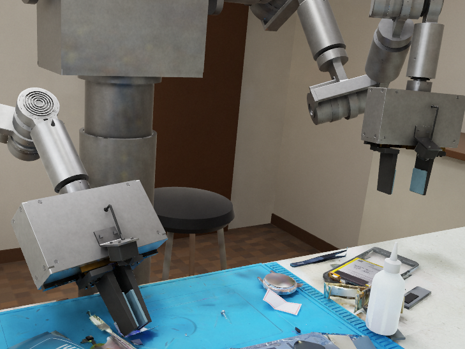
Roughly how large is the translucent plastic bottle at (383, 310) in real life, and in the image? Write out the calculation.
Physical size: about 7.2 cm
Endpoints: (379, 334), (390, 273)
Apparent size = sqrt((390 - 379)^2 + (334 - 273)^2) = 62 px
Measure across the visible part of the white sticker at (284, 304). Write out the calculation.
Physical size: about 4.4 cm
Endpoints: (264, 295), (298, 311)
Apparent size = sqrt((298 - 264)^2 + (311 - 295)^2) = 38 px
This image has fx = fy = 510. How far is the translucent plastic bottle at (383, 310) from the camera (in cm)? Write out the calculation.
Distance = focal length * physical size / apparent size = 510 * 7.2 / 62 = 59.2 cm
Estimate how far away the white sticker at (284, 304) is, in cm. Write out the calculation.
Distance = focal length * physical size / apparent size = 510 * 4.4 / 38 = 59.1 cm
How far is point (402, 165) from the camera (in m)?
2.04
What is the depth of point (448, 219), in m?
1.88
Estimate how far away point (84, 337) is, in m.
0.54
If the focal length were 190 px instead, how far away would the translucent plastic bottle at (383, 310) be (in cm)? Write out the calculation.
Distance = focal length * physical size / apparent size = 190 * 7.2 / 62 = 22.1 cm
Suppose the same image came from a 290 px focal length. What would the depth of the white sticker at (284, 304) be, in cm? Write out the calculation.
Distance = focal length * physical size / apparent size = 290 * 4.4 / 38 = 33.6 cm
